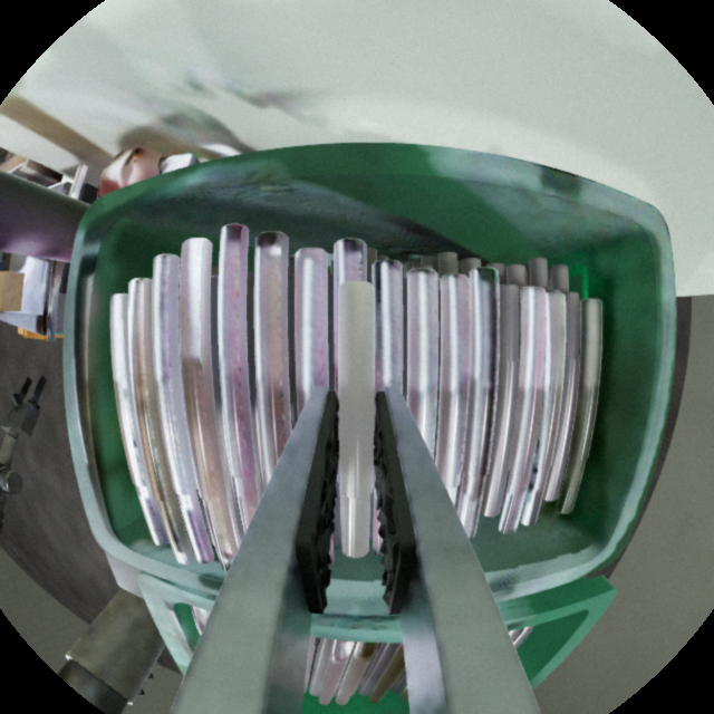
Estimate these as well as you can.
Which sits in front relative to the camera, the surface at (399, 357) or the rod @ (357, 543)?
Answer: the rod @ (357, 543)
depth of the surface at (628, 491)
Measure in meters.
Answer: 0.097 metres
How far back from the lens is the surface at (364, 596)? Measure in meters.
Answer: 0.105 metres
